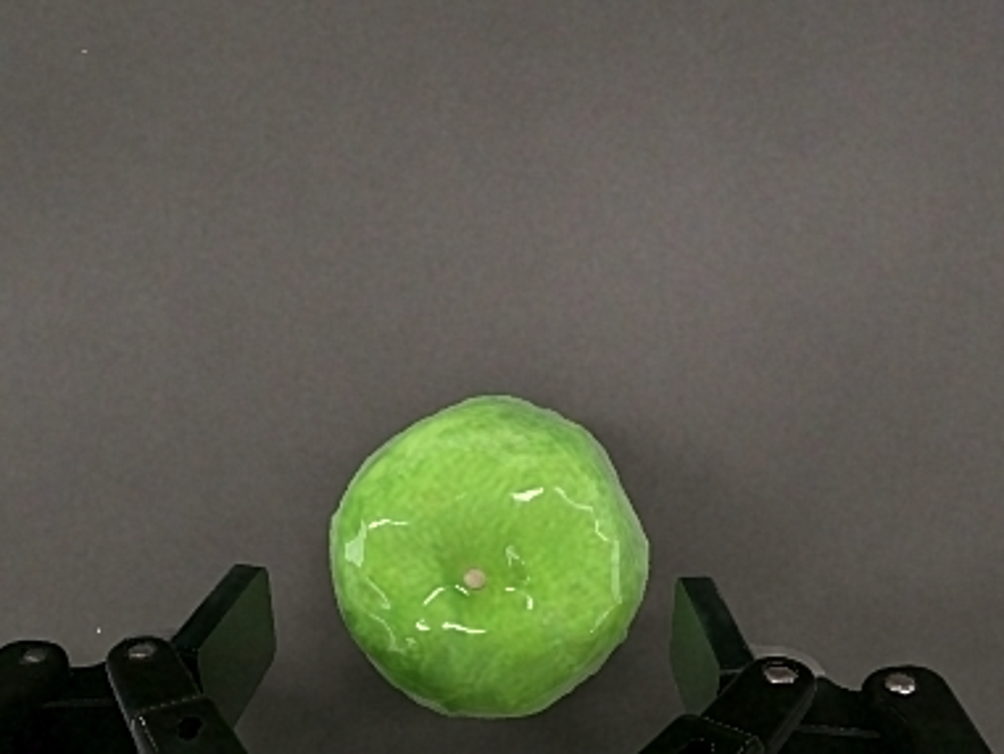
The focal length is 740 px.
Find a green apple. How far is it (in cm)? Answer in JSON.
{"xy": [533, 536], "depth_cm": 13.6}
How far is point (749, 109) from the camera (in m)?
0.220
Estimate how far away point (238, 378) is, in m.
0.212
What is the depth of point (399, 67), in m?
0.225
